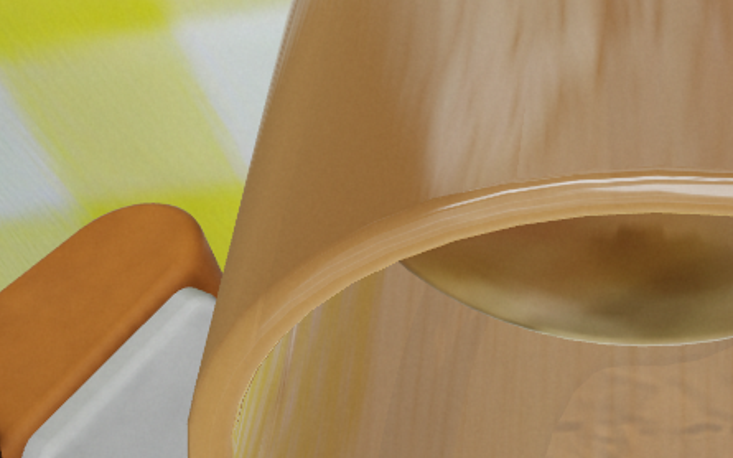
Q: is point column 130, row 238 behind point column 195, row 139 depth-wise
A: no
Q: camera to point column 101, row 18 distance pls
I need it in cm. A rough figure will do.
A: 22 cm
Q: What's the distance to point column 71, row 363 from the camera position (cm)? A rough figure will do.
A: 14 cm
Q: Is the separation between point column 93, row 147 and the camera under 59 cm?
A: yes
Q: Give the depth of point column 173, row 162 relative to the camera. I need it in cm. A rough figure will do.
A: 24 cm
